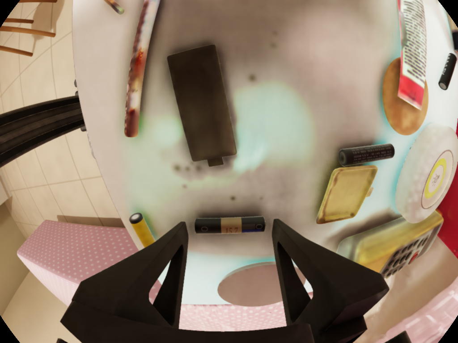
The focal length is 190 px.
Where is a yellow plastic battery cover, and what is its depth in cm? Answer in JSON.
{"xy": [349, 194], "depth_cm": 10.6}
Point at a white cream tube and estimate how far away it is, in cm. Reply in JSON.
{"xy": [409, 91], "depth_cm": 6.7}
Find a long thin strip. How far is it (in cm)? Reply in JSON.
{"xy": [133, 83], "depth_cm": 7.6}
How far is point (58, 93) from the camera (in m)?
0.699
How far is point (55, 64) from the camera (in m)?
0.619
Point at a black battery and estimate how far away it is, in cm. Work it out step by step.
Position in the image: (201, 223)
Endpoints: (194, 226), (265, 224)
Size in the image = √((265 − 194)² + (226 − 224)²) = 71 px
Real size ≈ 4.4 cm
Depth = focal length × real size / size in the image = 190 × 4.4 / 71 = 11.8 cm
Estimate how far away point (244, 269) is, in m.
0.136
